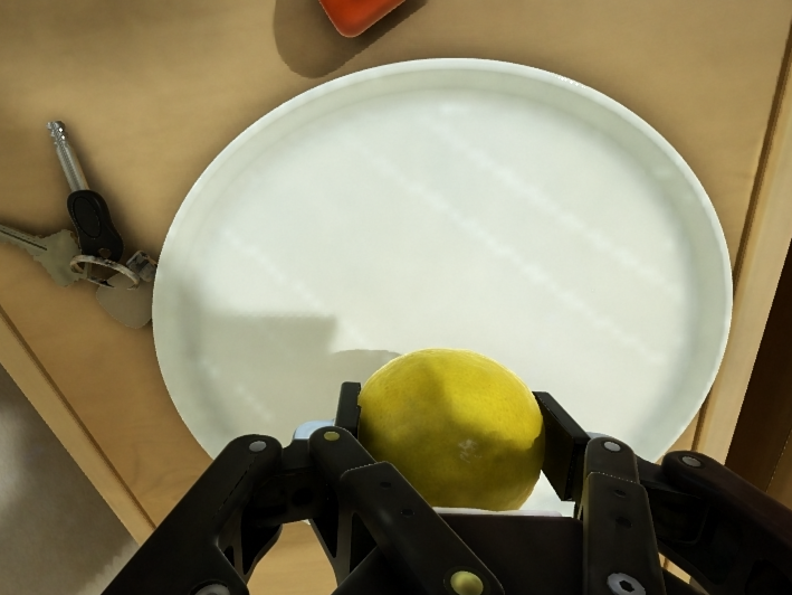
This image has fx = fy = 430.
Expressed in the hand's own frame, the displacement to the keys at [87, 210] is 14.7 centimetres to the left, 7.3 centimetres up and 3.5 centimetres forward.
